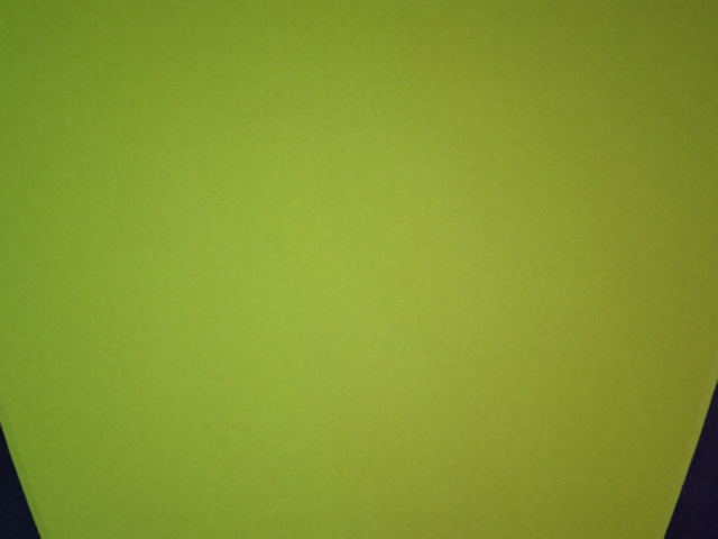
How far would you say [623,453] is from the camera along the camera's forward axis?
71 millimetres

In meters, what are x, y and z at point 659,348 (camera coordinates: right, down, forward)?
(0.034, 0.009, 0.070)

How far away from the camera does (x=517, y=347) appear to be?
0.240 feet

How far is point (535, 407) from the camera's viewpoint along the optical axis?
0.073m

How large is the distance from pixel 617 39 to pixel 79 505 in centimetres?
8.1

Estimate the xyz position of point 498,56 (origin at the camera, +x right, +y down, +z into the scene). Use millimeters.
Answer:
(17, -26, 73)

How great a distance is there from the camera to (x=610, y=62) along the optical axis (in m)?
0.071

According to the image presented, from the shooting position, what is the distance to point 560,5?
2.83 inches

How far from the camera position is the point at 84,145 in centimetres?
6.9

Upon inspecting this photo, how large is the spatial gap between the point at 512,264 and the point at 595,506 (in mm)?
30

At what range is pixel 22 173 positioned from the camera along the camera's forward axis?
67 millimetres

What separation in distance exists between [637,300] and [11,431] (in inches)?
2.80

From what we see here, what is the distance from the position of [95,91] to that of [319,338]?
0.127 feet

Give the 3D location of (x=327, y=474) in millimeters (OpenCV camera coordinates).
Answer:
(-4, 25, 75)

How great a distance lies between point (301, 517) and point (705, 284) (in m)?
0.054

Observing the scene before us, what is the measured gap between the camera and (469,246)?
0.243ft

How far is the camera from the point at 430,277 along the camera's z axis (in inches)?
2.93

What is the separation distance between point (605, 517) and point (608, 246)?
0.032 metres
